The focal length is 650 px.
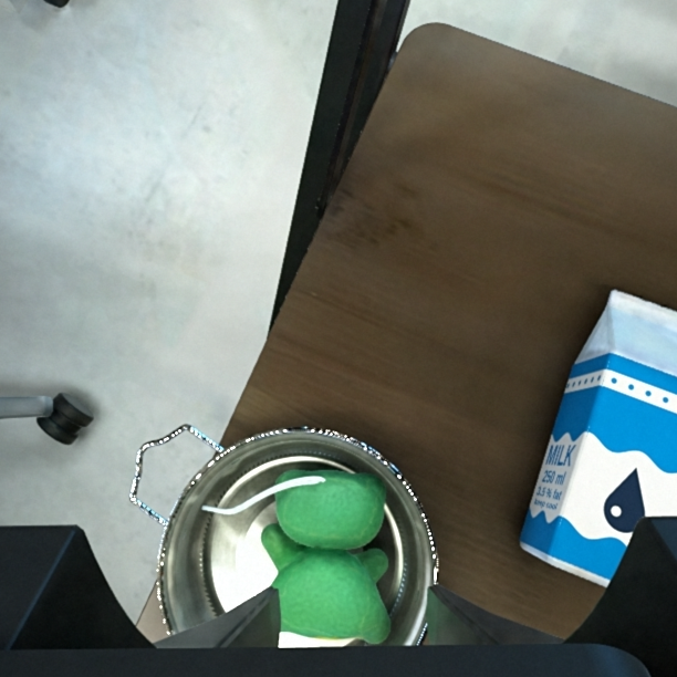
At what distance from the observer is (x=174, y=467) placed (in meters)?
0.970

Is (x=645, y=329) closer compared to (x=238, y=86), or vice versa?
(x=645, y=329)

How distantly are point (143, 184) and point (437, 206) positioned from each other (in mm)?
857

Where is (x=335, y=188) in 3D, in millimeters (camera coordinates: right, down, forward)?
(-1, -67, 288)

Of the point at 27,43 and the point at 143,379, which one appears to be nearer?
the point at 143,379

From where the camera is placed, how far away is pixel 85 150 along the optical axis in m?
1.050

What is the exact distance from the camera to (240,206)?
1030mm

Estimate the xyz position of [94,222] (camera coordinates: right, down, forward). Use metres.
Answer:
(-0.391, -0.185, 1.031)

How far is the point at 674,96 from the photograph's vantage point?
1.041m

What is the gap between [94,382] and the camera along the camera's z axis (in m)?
0.992

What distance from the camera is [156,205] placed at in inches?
40.68

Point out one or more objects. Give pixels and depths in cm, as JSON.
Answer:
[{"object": "green plush toy", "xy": [311, 519], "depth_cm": 23.3}, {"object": "grey office chair", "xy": [68, 413], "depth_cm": 92.0}]

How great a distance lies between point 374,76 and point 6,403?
0.765 metres

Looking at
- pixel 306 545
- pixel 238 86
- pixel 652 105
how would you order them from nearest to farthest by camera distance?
pixel 306 545 → pixel 652 105 → pixel 238 86

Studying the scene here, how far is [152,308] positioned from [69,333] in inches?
5.27

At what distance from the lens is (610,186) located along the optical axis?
0.286 m

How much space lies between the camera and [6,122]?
1061 millimetres

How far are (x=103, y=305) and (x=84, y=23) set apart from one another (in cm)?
49.6
